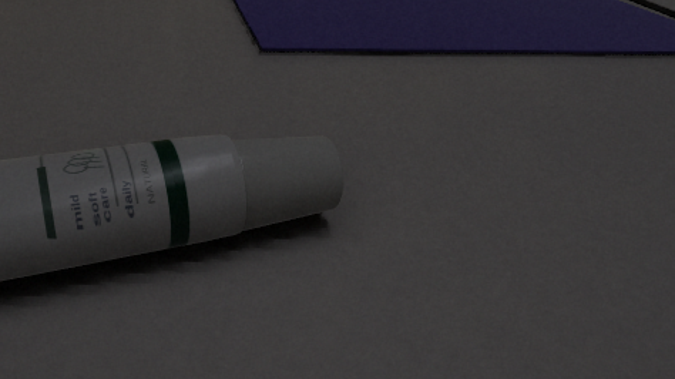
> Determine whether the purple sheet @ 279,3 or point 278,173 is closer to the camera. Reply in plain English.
Between the purple sheet @ 279,3 and point 278,173, the one that comes first in depth is point 278,173.
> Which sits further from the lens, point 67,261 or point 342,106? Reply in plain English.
Of point 342,106 and point 67,261, the more remote from the camera is point 342,106.
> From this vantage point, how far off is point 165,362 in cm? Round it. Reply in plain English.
The camera's distance to point 165,362 comes out to 10 cm.
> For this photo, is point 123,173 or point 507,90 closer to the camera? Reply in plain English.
Of point 123,173 and point 507,90, the camera is closer to point 123,173.
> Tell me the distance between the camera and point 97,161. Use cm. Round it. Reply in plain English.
Point 97,161 lies at roughly 12 cm from the camera.
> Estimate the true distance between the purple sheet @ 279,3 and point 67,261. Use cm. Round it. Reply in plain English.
As the crow flies, the purple sheet @ 279,3 to point 67,261 is 24 cm.
